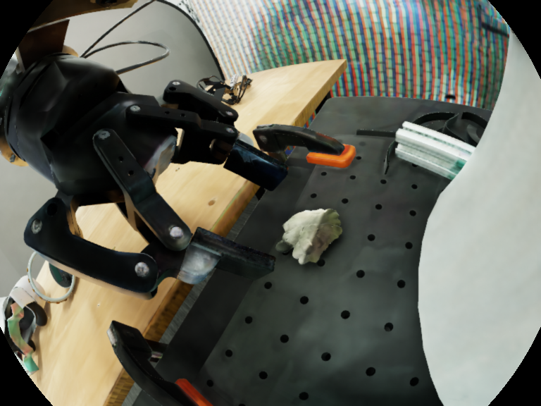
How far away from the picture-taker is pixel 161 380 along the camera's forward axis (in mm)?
77

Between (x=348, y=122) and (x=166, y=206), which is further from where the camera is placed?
(x=348, y=122)

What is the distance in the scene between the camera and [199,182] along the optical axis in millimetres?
252

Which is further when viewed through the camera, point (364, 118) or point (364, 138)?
point (364, 118)

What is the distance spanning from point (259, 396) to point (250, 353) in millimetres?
27

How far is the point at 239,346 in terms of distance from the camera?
10.0 centimetres

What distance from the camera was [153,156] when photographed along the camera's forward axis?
0.277 ft

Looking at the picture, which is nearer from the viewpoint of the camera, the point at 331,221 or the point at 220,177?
the point at 331,221

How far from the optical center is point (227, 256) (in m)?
0.079

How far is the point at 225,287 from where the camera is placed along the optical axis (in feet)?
0.476

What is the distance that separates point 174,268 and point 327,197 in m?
0.119

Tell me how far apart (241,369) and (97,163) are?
0.424 ft

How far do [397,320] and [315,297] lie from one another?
0.049 metres

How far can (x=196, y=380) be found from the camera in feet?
0.293

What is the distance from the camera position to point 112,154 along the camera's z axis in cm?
6.6

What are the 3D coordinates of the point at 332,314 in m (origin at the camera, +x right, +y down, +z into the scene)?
(0.034, 0.061, 0.097)

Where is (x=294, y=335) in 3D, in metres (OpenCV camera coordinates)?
(0.013, 0.073, 0.096)

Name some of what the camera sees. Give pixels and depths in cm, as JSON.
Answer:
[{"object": "black cable harness", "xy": [247, 83], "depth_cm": 39.6}]
